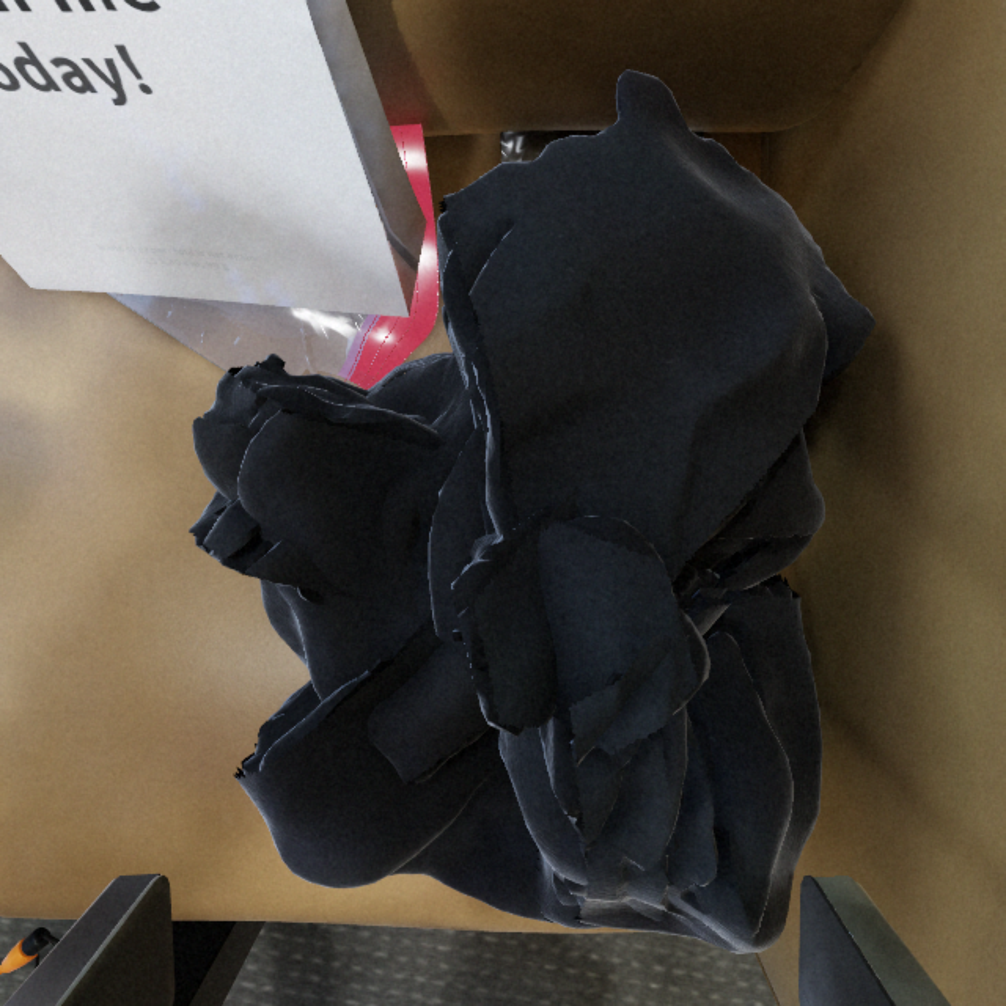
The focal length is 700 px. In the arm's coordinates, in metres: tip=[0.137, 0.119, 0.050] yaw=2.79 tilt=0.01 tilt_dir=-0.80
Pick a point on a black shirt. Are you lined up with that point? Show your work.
Black shirt: pixel (585, 543)
Going straight down, the gripper lands at: (496, 698)
Error right in the image ≈ 0.025 m
Error up in the image ≈ 0.039 m
Image right, in the arm's axes = (cos(yaw), sin(yaw)) = (cos(2.79), sin(2.79)) = (-0.939, 0.344)
Image up, in the arm's axes = (-sin(yaw), cos(yaw)) = (-0.344, -0.939)
Move = error right * image right + error up * image up = 0.025 * (-0.939, 0.344) + 0.039 * (-0.344, -0.939) = (-0.037, -0.028) m
Goal = tip + move = (0.137, 0.119) + (-0.037, -0.028) = (0.100, 0.091) m
Distance to move = sqrt((-0.037)^2 + (-0.028)^2) = 0.046 m
Lined up (within 0.02 m)? 0.046 >= 0.02, so no
